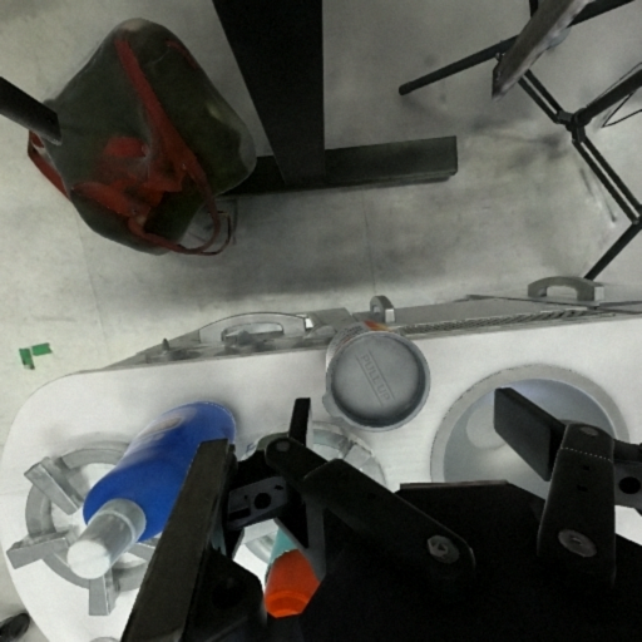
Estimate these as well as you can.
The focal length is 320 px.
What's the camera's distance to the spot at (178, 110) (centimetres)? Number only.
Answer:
45.6
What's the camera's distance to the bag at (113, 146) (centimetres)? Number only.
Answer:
54.3
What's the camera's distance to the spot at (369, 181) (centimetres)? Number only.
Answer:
63.8
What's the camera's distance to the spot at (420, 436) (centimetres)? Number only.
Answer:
26.6
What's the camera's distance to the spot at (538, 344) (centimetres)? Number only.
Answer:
25.6
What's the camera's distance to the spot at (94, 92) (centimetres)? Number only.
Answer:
56.1
